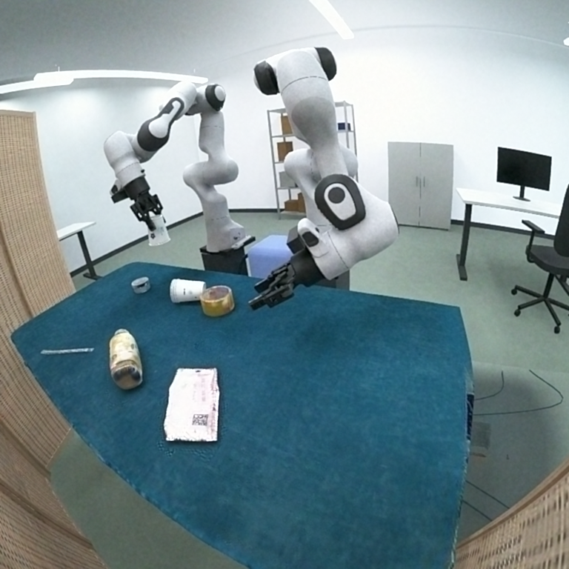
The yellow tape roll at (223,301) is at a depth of 75.9 centimetres.
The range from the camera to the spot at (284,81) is 49.8 centimetres.
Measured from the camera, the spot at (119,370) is 50.5 centimetres away.
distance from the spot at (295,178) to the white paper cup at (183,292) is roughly 50.2 centimetres
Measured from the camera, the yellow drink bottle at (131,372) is 51.9 centimetres away.
